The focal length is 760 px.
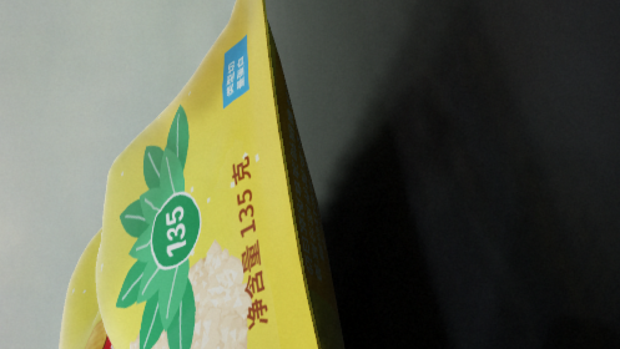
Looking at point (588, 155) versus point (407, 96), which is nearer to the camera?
point (588, 155)

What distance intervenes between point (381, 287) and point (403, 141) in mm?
43

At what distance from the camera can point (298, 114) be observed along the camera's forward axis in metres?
0.269

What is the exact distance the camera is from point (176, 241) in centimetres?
18.7

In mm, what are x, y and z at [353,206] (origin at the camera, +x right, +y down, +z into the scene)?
(13, 9, 222)

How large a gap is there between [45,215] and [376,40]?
20.7 centimetres

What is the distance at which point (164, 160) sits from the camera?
202 millimetres

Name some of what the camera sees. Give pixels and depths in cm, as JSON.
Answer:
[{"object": "large yellow chip bag", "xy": [162, 305], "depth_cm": 18.2}]

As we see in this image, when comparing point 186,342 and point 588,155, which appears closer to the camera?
point 588,155

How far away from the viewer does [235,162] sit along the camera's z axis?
7.08 inches

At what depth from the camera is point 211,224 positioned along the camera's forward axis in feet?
0.590

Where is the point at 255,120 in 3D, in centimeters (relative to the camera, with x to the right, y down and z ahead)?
(-1.3, -1.3, 17.8)

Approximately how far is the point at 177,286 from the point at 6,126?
7.03 inches

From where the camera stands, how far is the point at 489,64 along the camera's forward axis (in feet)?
0.484

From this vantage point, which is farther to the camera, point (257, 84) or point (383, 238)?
point (383, 238)

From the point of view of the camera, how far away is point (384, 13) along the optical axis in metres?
0.194

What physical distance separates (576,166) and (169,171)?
110mm

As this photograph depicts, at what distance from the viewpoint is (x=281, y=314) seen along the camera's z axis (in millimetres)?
156
